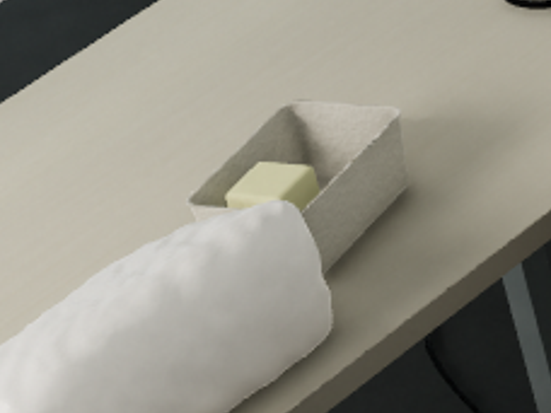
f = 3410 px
> How far off is point [460, 264] from whoever took this picture, in m? Number only.
2.87
> What's the depth to point [30, 235], in m? Number only.
3.11
> What distance is point [453, 129] from the camera at, in m? Number only.
3.08
> Guess how far point [368, 344] is from the lens. I need it in m. Number only.
2.80
